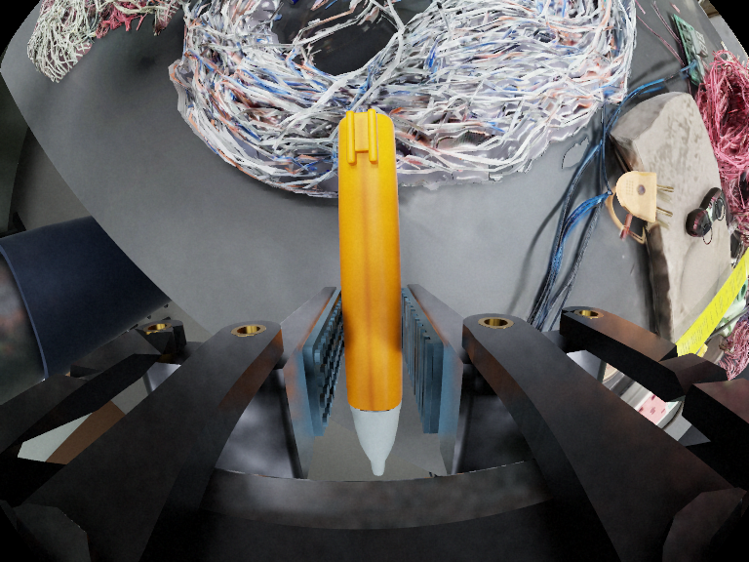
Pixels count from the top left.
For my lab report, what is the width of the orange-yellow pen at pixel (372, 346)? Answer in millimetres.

20 mm or so.

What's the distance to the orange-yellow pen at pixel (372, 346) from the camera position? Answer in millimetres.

About 100 mm from the camera.

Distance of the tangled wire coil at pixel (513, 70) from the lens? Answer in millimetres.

Approximately 121 mm.

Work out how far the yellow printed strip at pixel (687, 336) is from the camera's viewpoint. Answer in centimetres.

Roughly 15.5 cm from the viewpoint.

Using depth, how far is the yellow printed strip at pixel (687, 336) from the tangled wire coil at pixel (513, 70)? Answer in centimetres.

I'd say 25.5 cm.

